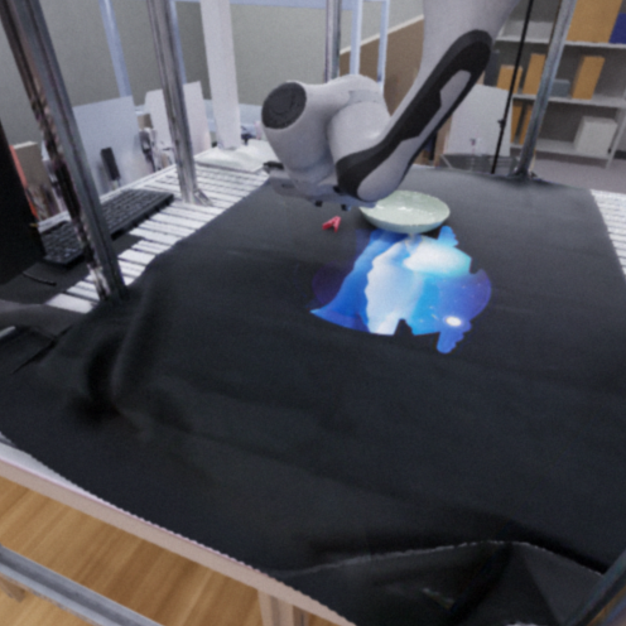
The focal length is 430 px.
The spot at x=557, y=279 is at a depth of 0.759 metres.
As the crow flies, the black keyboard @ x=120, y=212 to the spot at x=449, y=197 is 0.766 metres.
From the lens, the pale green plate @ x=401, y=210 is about 1.011 metres away.
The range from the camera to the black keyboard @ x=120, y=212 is 0.933 metres.
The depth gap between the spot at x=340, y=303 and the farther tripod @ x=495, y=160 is 1.749 metres.
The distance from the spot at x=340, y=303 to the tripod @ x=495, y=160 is 2.194 metres.
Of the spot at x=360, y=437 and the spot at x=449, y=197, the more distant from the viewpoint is the spot at x=449, y=197.
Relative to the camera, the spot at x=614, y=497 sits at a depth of 0.416 metres.
